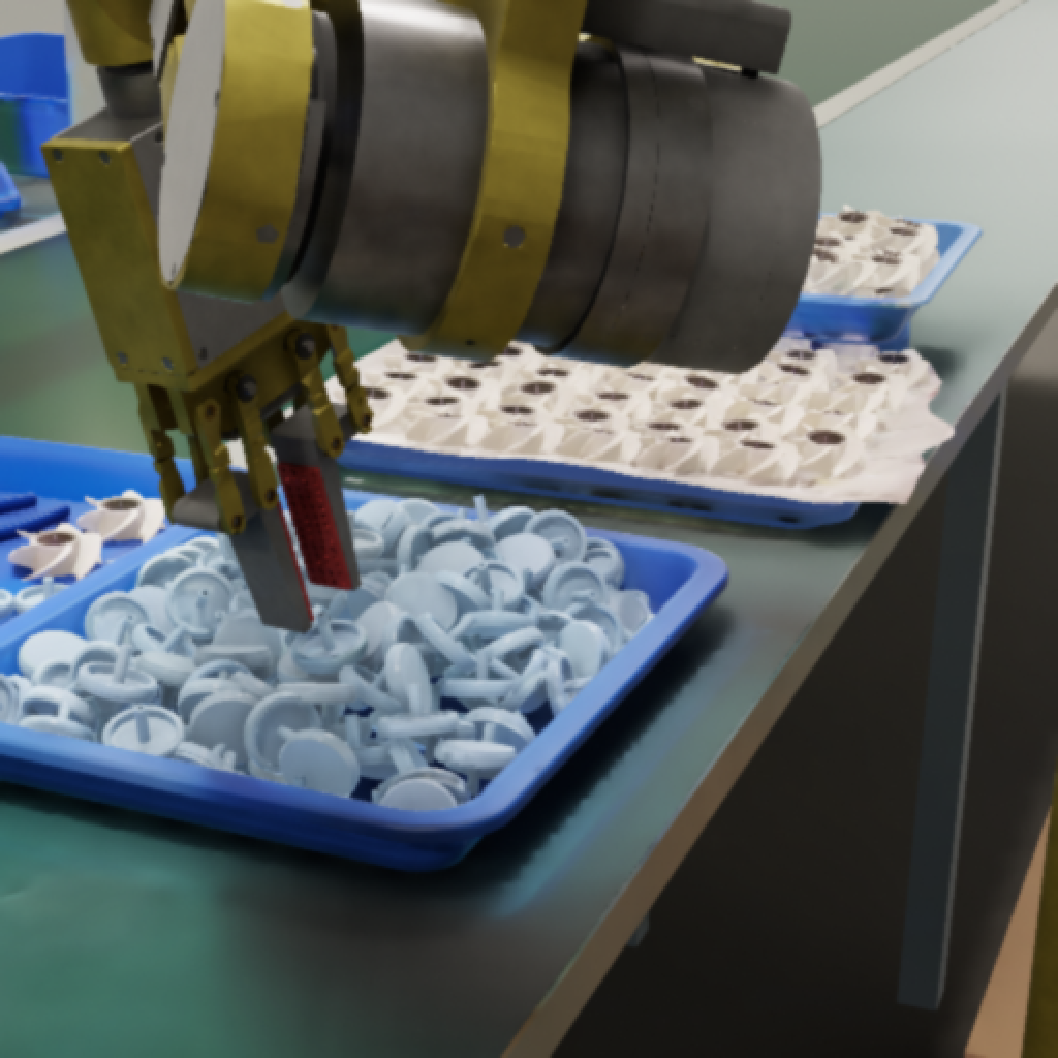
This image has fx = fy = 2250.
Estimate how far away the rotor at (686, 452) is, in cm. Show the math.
Real size ≈ 4.3 cm
Edges: (644, 452), (721, 452)
Apparent size = 721 − 644 = 77 px
Depth = focal length × real size / apparent size = 2250 × 4.3 / 77 = 125.6 cm
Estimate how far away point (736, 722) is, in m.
0.981
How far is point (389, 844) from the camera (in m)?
0.833
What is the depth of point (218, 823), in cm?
86.4
